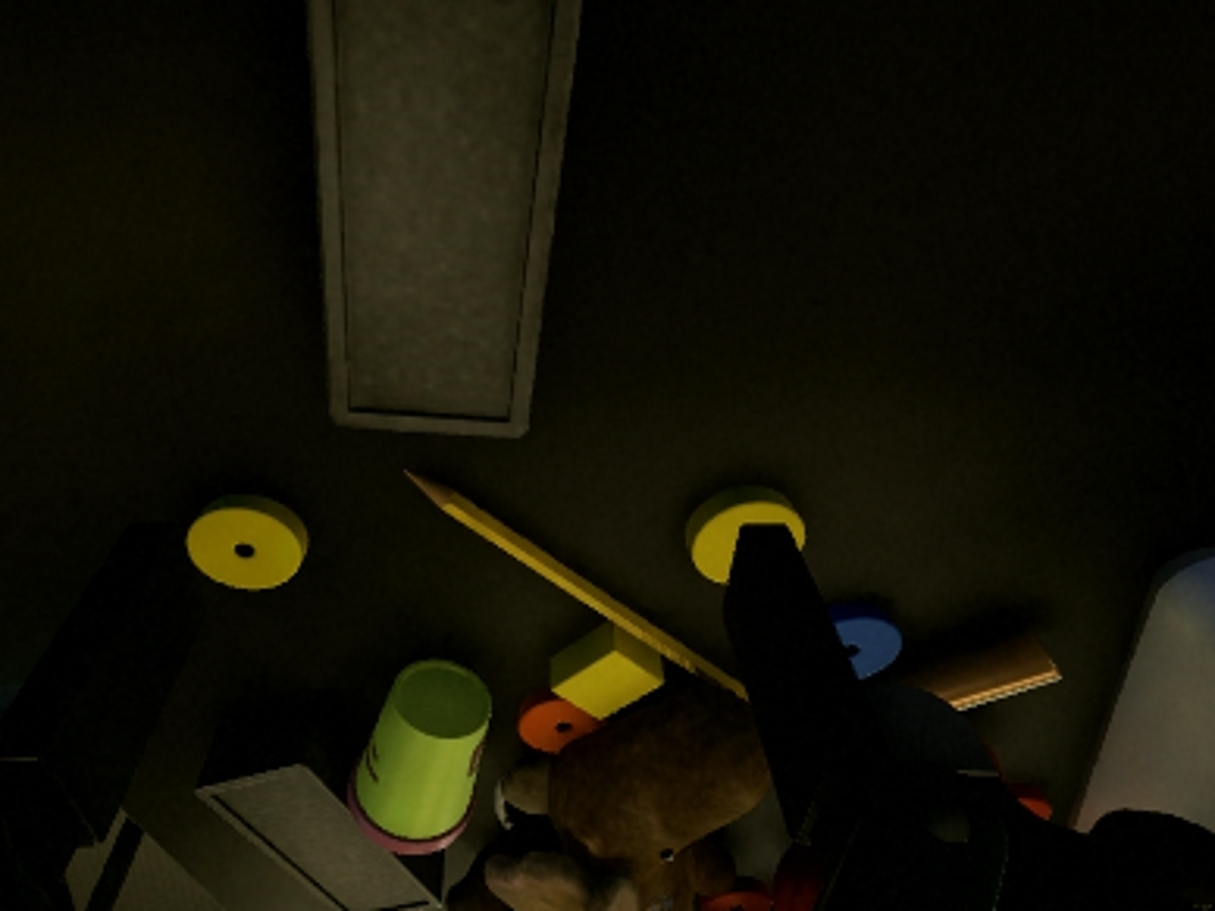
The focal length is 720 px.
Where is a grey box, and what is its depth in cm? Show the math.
Location: (433, 198)
Edges: (316, 178), (559, 178)
Size in the image = 559 - 316 = 243 px
Actual size: about 4.9 cm
Depth = focal length * actual size / size in the image = 720 * 4.9 / 243 = 14.5 cm
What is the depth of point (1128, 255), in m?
0.184
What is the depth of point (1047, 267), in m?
0.186
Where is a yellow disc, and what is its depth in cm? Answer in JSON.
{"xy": [236, 555], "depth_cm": 22.9}
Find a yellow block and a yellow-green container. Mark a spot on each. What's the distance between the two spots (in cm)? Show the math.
Yellow block: pixel (612, 652), depth: about 24.7 cm
Yellow-green container: pixel (414, 746), depth: about 24.3 cm
Gap in the image plane: about 7.4 cm
Depth gap = 24.7 - 24.3 = 0.4 cm
Distance = sqrt(gap in the image plane^2 + depth gap^2) = sqrt(7.4^2 + 0.4^2) = 7.4 cm
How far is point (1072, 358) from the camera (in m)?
0.201
